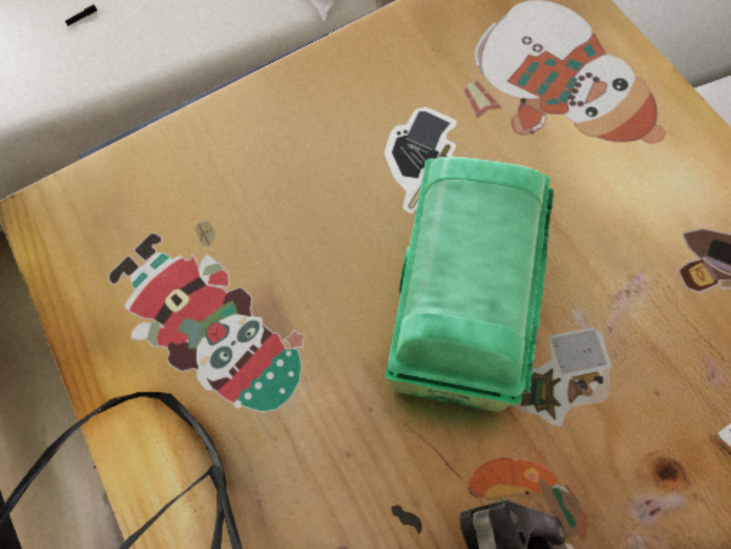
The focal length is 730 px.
**Question:** Which of the two, the spot at pixel 513,509 or the spot at pixel 188,221, is further from the camera?
**Answer:** The spot at pixel 188,221.

**Question:** Give me the range from the camera to the green treasure chest at 492,314.
**Answer:** 394 mm.

**Question:** how far away is the spot at pixel 16,321 from the camera in this shot
**Answer:** 1517 mm.

**Question:** The spot at pixel 442,421: more than 1000 mm from the lens or not?
**Answer:** No.

**Question:** Camera distance of the spot at pixel 667,320?
**Answer:** 494 mm.

